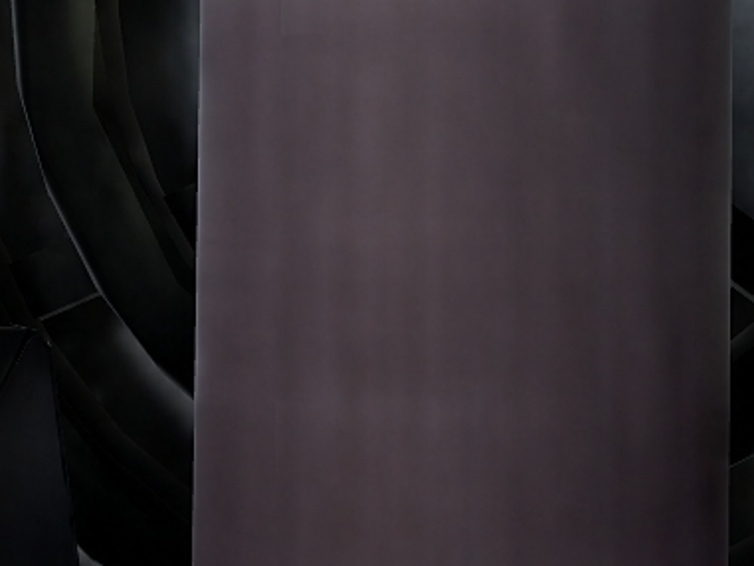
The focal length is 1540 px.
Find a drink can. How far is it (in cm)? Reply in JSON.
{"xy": [367, 56], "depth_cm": 6.8}
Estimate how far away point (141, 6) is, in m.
0.108
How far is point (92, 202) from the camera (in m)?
0.096
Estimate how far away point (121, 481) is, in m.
0.096
